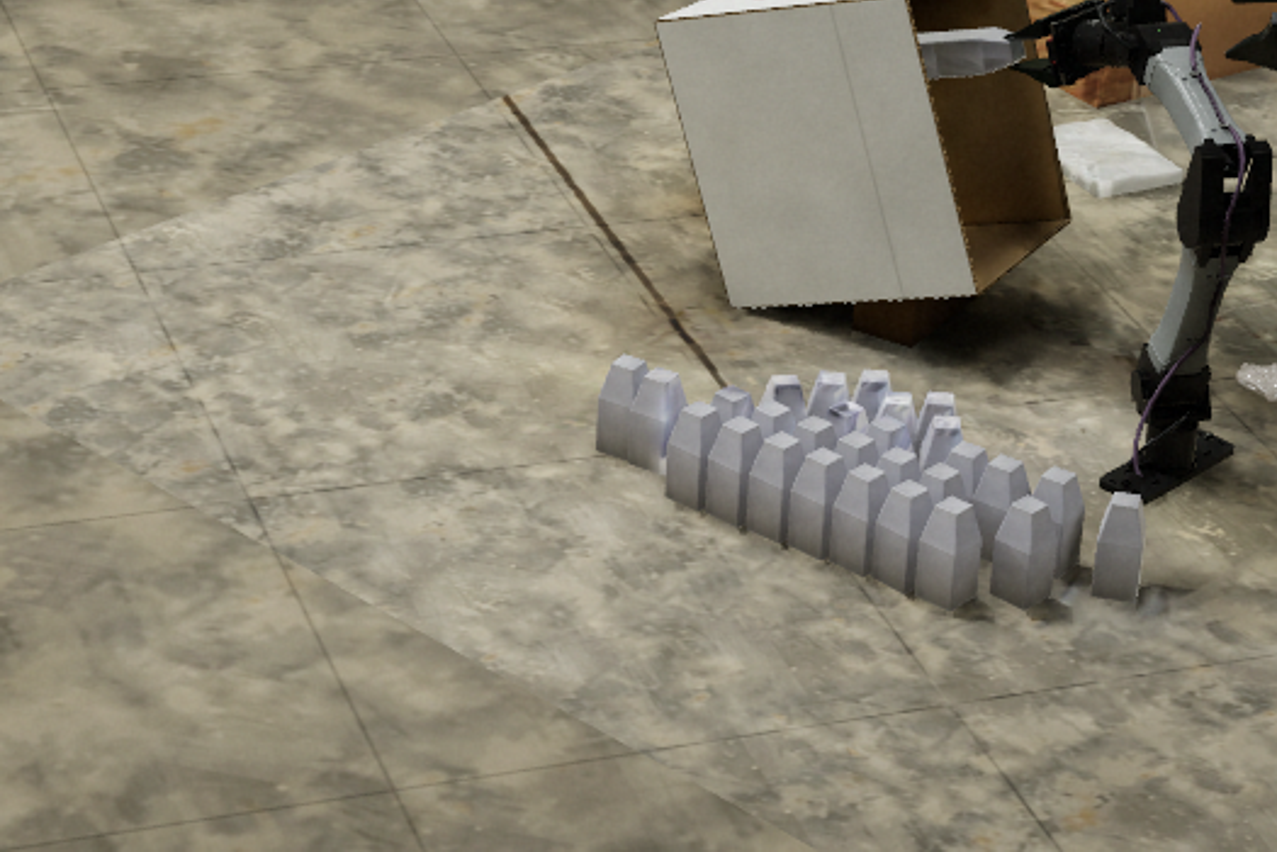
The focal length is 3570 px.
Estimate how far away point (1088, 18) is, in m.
4.407
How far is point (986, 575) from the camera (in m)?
4.121
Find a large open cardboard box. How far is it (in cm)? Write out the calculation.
Pixel: (854, 101)
Endpoints: (693, 172), (1045, 98)
Apparent span = √((1045 - 693)² + (172 - 98)²) = 360 px
Physical span ≈ 46.7 cm
Distance from the camera = focal length · physical span / apparent span = 3570 · 46.7 / 360 = 463.1 cm
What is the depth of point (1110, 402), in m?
4.519
